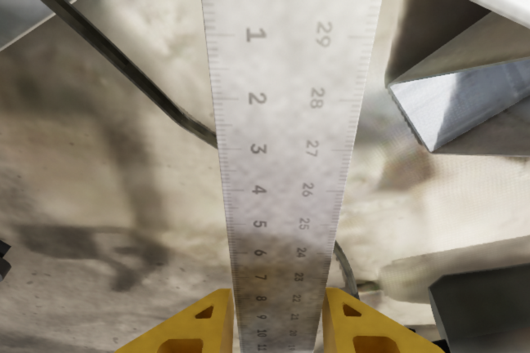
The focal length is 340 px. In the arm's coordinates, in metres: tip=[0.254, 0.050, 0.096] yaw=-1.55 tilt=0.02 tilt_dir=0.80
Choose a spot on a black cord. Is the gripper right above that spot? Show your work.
Black cord: at (105, 46)
Where the gripper would land: (279, 125)
Offset right in the picture ≈ -0.067 m
Offset up in the picture ≈ 0.053 m
Picture right, in the arm's axes = (cos(yaw), sin(yaw)) = (cos(-1.55), sin(-1.55)) = (0.021, -1.000)
Picture up, in the arm's axes = (-sin(yaw), cos(yaw)) = (1.000, 0.021)
Move = offset right × picture right + offset up × picture up = -0.067 × (0.021, -1.000) + 0.053 × (1.000, 0.021) = (0.052, 0.068) m
Goal = tip + move = (0.254, 0.050) + (0.052, 0.068) = (0.306, 0.118) m
Length of the move = √(0.052² + 0.068²) = 0.086 m
Lined up (within 0.02 m)? 0.086 ≥ 0.02, so no
